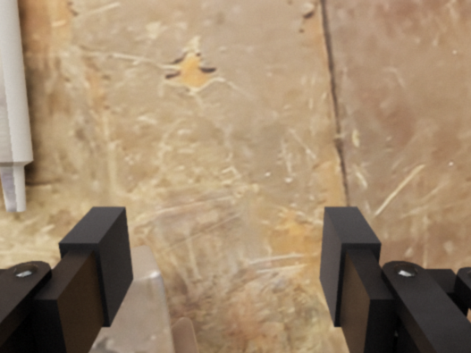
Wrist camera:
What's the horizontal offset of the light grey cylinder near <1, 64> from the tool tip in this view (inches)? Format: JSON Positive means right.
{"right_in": -3.9}
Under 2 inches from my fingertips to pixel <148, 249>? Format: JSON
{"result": false}
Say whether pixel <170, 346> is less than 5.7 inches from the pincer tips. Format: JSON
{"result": true}
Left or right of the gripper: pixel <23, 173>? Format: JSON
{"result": "left"}
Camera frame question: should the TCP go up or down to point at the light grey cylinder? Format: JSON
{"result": "up"}
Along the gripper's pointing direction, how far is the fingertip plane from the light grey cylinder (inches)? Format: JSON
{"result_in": 4.0}
